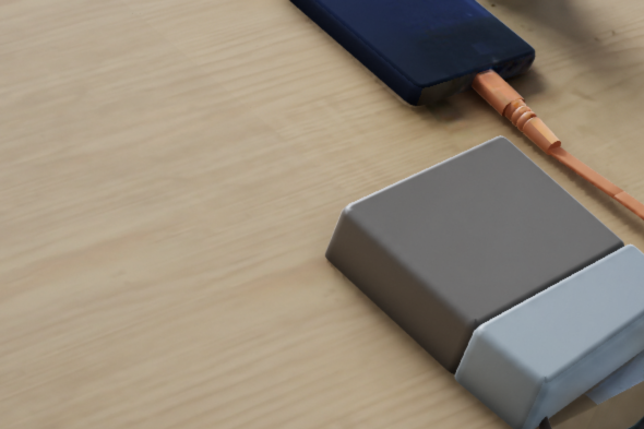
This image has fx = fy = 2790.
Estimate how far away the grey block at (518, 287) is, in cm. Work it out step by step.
True span ≈ 9.9 cm
Edge pixels: (402, 179), (610, 373)
Span in pixels = √((610 - 402)² + (373 - 179)²) = 284 px
Distance = focal length · true span / span in pixels = 2790 · 9.9 / 284 = 97.3 cm
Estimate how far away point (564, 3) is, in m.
1.15
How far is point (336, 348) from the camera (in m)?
0.92
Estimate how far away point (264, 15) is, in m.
1.07
